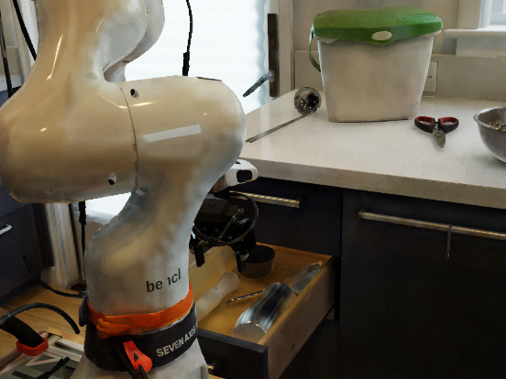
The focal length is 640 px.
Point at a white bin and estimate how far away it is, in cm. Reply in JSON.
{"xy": [386, 82], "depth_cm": 140.6}
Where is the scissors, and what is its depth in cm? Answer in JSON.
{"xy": [437, 137], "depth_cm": 128.7}
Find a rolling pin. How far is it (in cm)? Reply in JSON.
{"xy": [218, 292], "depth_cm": 132.9}
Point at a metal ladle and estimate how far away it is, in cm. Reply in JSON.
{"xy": [302, 98], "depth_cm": 156.4}
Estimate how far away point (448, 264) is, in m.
1.150
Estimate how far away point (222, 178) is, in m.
1.125
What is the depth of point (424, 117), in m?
1.421
